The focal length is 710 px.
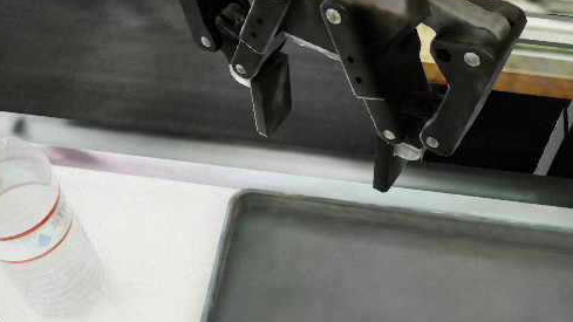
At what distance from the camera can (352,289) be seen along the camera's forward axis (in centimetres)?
54.1

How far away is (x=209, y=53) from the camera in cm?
172.4

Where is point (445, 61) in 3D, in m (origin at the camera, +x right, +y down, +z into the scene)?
(0.053, -0.033, 0.235)

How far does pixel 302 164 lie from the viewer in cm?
82.2

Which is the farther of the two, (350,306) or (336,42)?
(350,306)

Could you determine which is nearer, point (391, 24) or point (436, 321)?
point (391, 24)

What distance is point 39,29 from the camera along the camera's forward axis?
5.854ft

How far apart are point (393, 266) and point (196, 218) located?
16.5 centimetres

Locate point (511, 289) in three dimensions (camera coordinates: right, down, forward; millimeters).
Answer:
(173, 99, 536)

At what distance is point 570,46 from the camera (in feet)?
2.22

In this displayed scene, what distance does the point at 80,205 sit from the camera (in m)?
0.60

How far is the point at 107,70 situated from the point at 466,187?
1123mm

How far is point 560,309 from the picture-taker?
0.53 metres

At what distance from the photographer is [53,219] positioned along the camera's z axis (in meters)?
0.44

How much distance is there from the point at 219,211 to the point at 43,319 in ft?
0.51

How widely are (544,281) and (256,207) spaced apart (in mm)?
236

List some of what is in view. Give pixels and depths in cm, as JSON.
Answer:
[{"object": "water bottle", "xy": [15, 220], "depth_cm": 41.7}]

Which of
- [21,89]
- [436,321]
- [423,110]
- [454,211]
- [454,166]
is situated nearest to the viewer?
[423,110]
